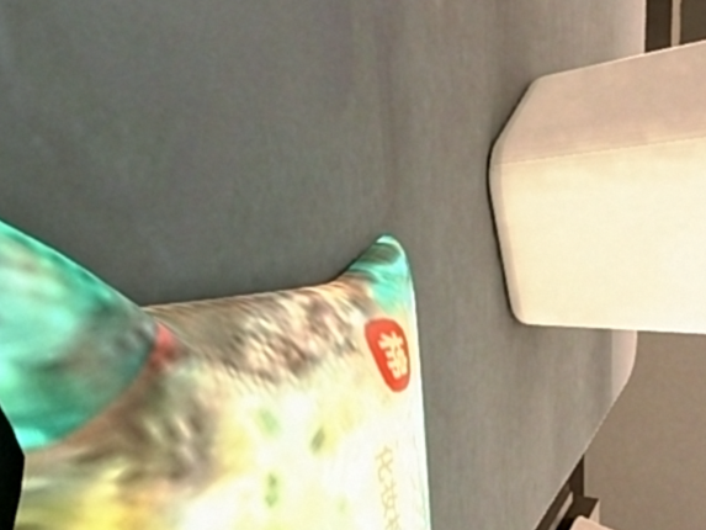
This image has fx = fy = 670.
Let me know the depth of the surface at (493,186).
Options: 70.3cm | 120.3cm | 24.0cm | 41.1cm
41.1cm
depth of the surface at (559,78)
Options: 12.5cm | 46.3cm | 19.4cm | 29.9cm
46.3cm
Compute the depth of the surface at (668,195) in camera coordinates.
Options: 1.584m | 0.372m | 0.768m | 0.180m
0.372m
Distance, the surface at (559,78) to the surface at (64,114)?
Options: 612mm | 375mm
375mm
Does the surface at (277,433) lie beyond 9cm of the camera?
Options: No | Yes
Yes
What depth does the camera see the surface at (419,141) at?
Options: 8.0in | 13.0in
13.0in
